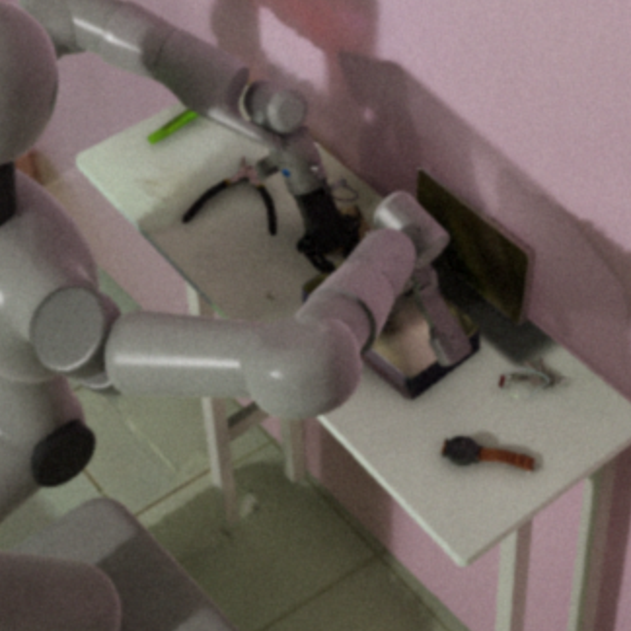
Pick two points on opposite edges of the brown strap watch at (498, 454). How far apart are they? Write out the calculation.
Actual span ≈ 12.1 cm
Opposite edges: (442, 448), (535, 458)
Span in the image = √((535 − 442)² + (458 − 448)²) = 94 px
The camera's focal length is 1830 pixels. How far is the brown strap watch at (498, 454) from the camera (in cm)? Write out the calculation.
Distance from the camera = focal length × actual span ÷ span in the image = 1830 × 12.1 ÷ 94 = 235.6 cm
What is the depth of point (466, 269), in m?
2.575
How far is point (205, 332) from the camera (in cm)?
204.2
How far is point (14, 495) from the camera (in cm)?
250.0
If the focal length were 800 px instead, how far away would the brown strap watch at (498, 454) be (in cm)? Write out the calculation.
Distance from the camera = focal length × actual span ÷ span in the image = 800 × 12.1 ÷ 94 = 103.0 cm
